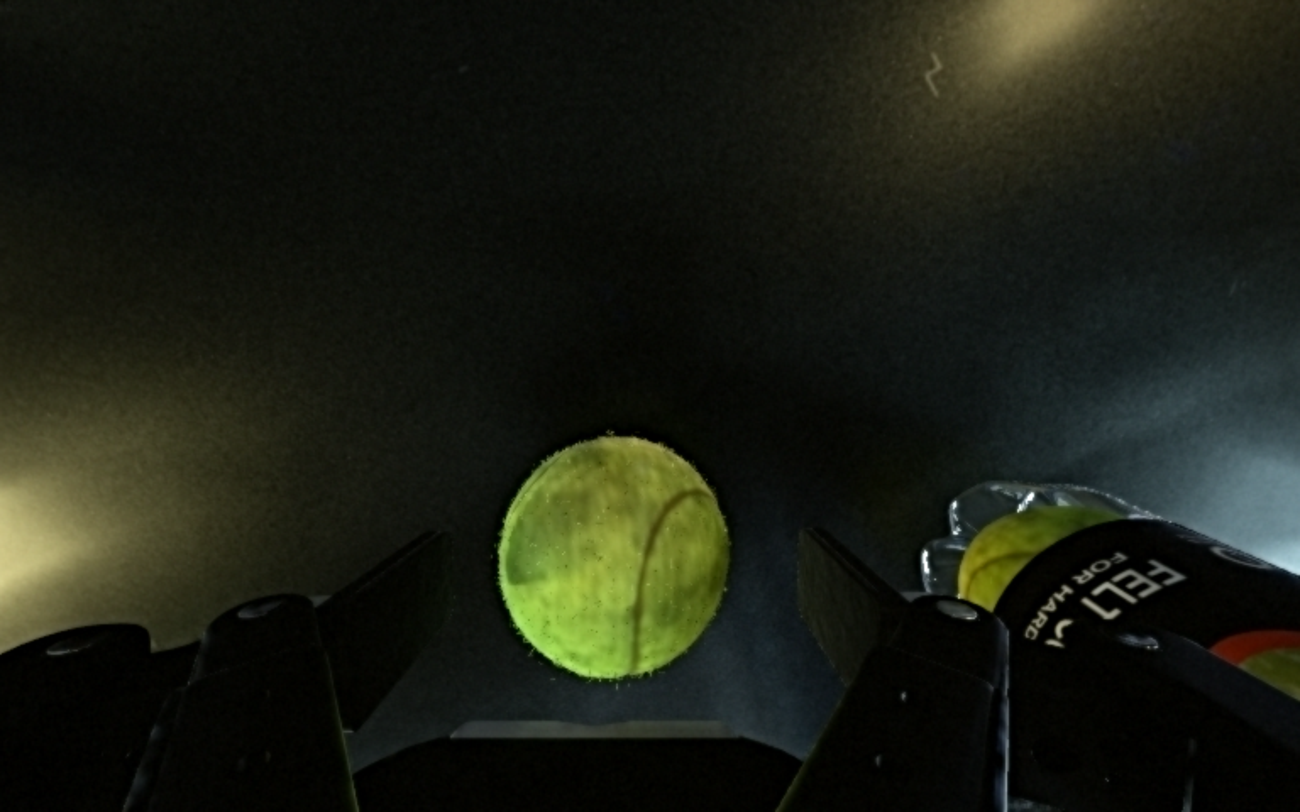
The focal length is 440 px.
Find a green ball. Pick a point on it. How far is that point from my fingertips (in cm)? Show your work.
Where the fingertips would meet: at (628, 547), depth ~ 12.1 cm
Green ball: at (645, 579), depth ~ 10.3 cm
Ahead = object depth - fingertip depth = 10.3 - 12.1 = -1.8 cm
Right of the fingertips ~ 0.5 cm
Down from the fingertips ~ 0.2 cm
Straight-line distance = sqrt(ahead**2 + right**2 + down**2) = sqrt((-1.8)**2 + 0.5**2 + 0.2**2) = 1.9 cm
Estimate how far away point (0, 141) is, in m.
0.14
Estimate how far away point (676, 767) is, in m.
0.04
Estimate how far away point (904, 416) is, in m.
0.16
